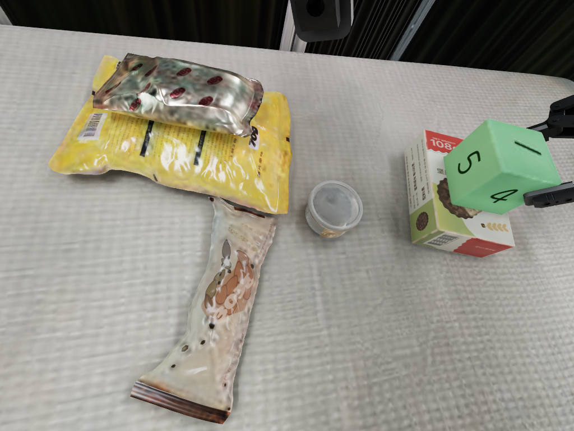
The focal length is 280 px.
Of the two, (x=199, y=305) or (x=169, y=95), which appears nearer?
(x=199, y=305)

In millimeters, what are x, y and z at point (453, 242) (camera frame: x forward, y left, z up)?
(324, -195, -31)

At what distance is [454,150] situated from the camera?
0.33 metres

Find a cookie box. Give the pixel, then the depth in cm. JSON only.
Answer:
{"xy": [472, 233], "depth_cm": 31.0}

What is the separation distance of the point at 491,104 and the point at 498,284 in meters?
0.36

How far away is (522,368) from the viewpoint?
0.31m

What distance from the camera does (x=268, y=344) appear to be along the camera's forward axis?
0.27m

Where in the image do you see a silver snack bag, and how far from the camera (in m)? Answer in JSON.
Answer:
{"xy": [231, 96], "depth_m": 0.281}

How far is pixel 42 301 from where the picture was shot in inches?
9.58

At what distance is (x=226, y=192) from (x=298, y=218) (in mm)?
91

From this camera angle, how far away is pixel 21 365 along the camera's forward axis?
22.2 cm

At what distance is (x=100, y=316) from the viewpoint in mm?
247

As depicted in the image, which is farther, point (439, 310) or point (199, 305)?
point (439, 310)

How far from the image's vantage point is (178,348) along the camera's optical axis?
229mm

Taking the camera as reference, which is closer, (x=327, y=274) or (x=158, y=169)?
(x=158, y=169)

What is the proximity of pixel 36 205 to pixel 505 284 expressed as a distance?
0.54m

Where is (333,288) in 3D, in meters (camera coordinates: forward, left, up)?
(0.302, -0.051, -0.079)

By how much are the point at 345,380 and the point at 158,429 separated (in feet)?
0.54

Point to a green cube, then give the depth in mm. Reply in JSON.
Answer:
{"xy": [494, 160], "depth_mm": 273}

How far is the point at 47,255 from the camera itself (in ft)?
0.85
